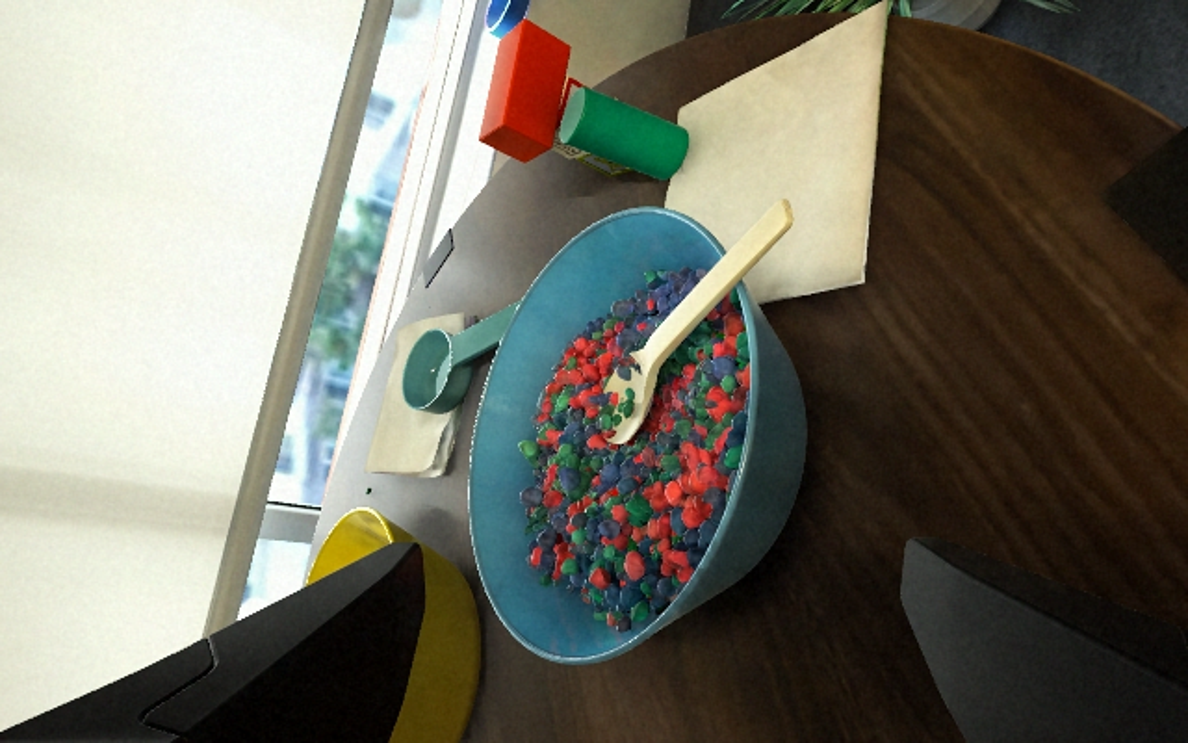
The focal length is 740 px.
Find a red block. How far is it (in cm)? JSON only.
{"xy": [529, 127], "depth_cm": 37.1}
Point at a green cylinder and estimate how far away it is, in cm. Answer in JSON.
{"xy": [626, 125], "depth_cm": 36.3}
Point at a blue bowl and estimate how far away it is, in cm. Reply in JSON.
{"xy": [554, 623], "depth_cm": 29.2}
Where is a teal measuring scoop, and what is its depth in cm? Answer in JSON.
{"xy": [439, 383], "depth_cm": 54.5}
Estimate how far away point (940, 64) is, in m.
0.275
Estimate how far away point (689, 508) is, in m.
0.258
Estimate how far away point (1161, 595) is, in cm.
18.5
